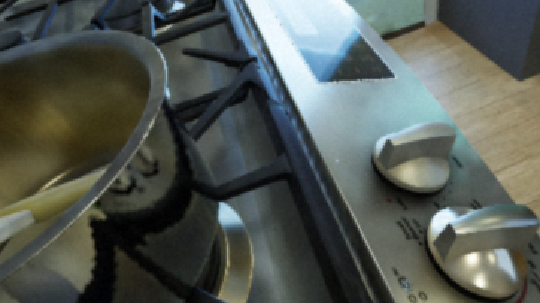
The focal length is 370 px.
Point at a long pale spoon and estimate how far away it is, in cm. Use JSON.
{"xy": [27, 215], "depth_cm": 15.7}
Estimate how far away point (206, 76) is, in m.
0.473
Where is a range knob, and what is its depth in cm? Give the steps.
Position in the image: (485, 267)
Endpoints: (426, 253), (523, 253)
Apparent size = 523 − 426 = 97 px
Real size ≈ 5.3 cm
Distance from the camera = focal length × real size / apparent size = 370 × 5.3 / 97 = 20.2 cm
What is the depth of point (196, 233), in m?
0.183
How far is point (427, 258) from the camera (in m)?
0.206
